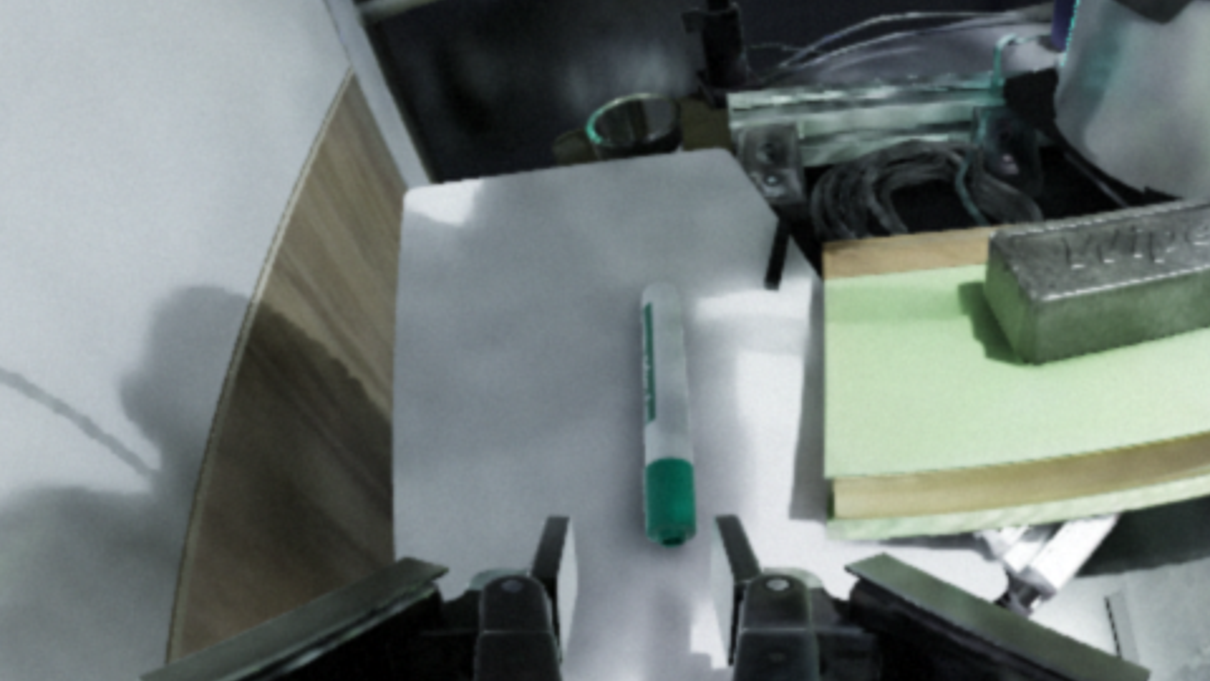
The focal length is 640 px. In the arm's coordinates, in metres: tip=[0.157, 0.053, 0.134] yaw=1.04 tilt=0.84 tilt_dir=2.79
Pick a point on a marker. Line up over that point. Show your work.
Marker: at (671, 397)
Spot straight below the gripper: (671, 599)
Gap right in the picture ≈ 0.005 m
Gap up in the picture ≈ 0.070 m
Picture right, in the arm's axes = (cos(yaw), sin(yaw)) = (cos(1.04), sin(1.04)) = (0.506, 0.862)
Picture up, in the arm's axes = (-sin(yaw), cos(yaw)) = (-0.862, 0.506)
Move = gap right × picture right + gap up × picture up = 0.005 × (0.506, 0.862) + 0.070 × (-0.862, 0.506) = (-0.058, 0.040) m
Goal = tip + move = (0.157, 0.053) + (-0.058, 0.040) = (0.099, 0.093) m
Length of the move = √((-0.058)² + 0.040²) = 0.070 m
Lined up before moving (within 0.02 m)? 0.070 ≥ 0.02, so no
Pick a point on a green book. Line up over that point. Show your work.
Green book: at (898, 361)
Spot straight below the gripper: (671, 599)
Gap right in the picture ≈ 0.087 m
Gap up in the picture ≈ 0.071 m
Picture right, in the arm's axes = (cos(yaw), sin(yaw)) = (cos(1.04), sin(1.04)) = (0.506, 0.862)
Picture up, in the arm's axes = (-sin(yaw), cos(yaw)) = (-0.862, 0.506)
Move = gap right × picture right + gap up × picture up = 0.087 × (0.506, 0.862) + 0.071 × (-0.862, 0.506) = (-0.017, 0.111) m
Goal = tip + move = (0.157, 0.053) + (-0.017, 0.111) = (0.140, 0.164) m
Length of the move = √((-0.017)² + 0.111²) = 0.112 m
Lined up before moving (within 0.02 m)? 0.112 ≥ 0.02, so no
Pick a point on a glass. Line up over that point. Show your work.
Glass: at (656, 112)
Spot straight below the gripper: (671, 599)
Gap right in the picture ≈ 0.000 m
Gap up in the picture ≈ 0.330 m
Picture right, in the arm's axes = (cos(yaw), sin(yaw)) = (cos(1.04), sin(1.04)) = (0.506, 0.862)
Picture up, in the arm's axes = (-sin(yaw), cos(yaw)) = (-0.862, 0.506)
Move = gap right × picture right + gap up × picture up = 0.000 × (0.506, 0.862) + 0.330 × (-0.862, 0.506) = (-0.284, 0.167) m
Goal = tip + move = (0.157, 0.053) + (-0.284, 0.167) = (-0.127, 0.220) m
Length of the move = √((-0.284)² + 0.167²) = 0.329 m
Lined up before moving (within 0.02 m)? 0.329 ≥ 0.02, so no
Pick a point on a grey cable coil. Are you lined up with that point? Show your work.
Grey cable coil: at (994, 190)
Spot straight below the gripper: (671, 599)
Gap right in the picture ≈ 0.199 m
Gap up in the picture ≈ 0.216 m
Picture right, in the arm's axes = (cos(yaw), sin(yaw)) = (cos(1.04), sin(1.04)) = (0.506, 0.862)
Picture up, in the arm's axes = (-sin(yaw), cos(yaw)) = (-0.862, 0.506)
Move = gap right × picture right + gap up × picture up = 0.199 × (0.506, 0.862) + 0.216 × (-0.862, 0.506) = (-0.085, 0.281) m
Goal = tip + move = (0.157, 0.053) + (-0.085, 0.281) = (0.072, 0.334) m
Length of the move = √((-0.085)² + 0.281²) = 0.294 m
Lined up (within 0.02 m)? 0.294 ≥ 0.02, so no
